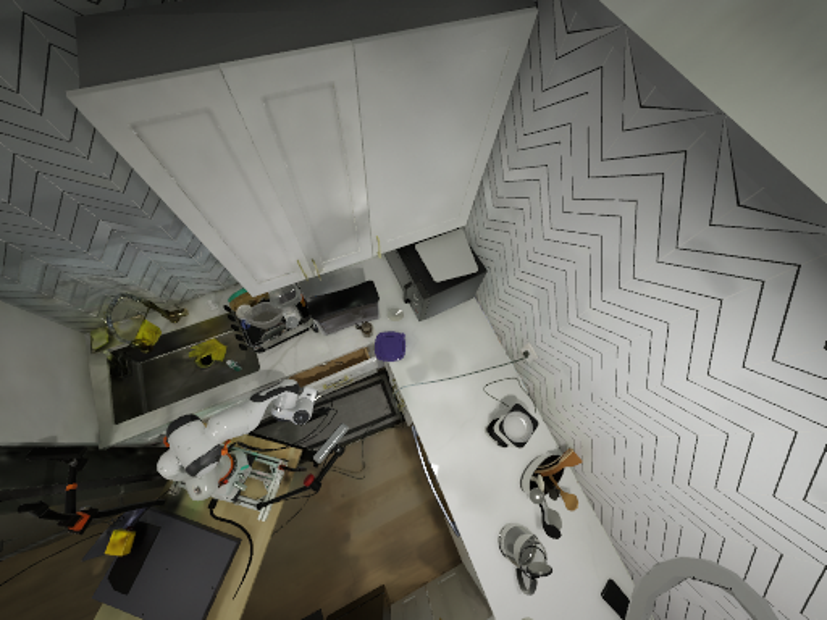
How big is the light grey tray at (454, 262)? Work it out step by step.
Physical span ≈ 25.2 cm
Edge pixels: (425, 265), (469, 249)
Apparent span = sqrt((469 - 425)^2 + (265 - 249)^2) = 47 px
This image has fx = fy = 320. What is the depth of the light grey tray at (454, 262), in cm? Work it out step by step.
Distance = focal length * physical span / apparent span = 320 * 25.2 / 47 = 171.6 cm
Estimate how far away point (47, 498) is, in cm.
128.0
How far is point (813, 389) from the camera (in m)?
0.623
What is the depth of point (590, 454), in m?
1.408
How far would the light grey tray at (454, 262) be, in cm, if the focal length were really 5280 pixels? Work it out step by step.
Distance = focal length * physical span / apparent span = 5280 * 25.2 / 47 = 2831.0 cm
